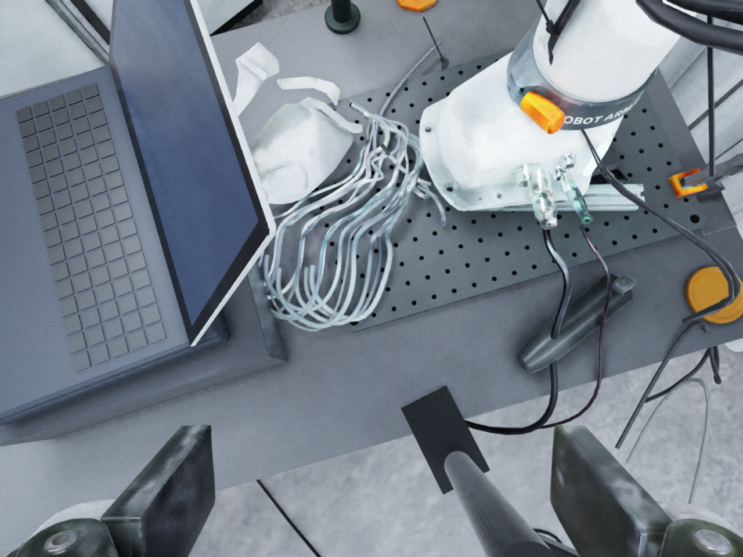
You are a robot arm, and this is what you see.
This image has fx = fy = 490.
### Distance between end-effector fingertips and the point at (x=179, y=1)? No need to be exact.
About 33 cm.

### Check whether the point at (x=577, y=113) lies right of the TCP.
Yes.

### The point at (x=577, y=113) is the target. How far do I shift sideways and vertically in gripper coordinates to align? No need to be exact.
Right by 19 cm, up by 14 cm.

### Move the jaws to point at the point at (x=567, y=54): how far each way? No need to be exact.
Right by 16 cm, up by 18 cm.

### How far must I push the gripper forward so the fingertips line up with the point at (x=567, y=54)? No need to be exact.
About 31 cm.

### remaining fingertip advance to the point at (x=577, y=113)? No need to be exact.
About 34 cm.

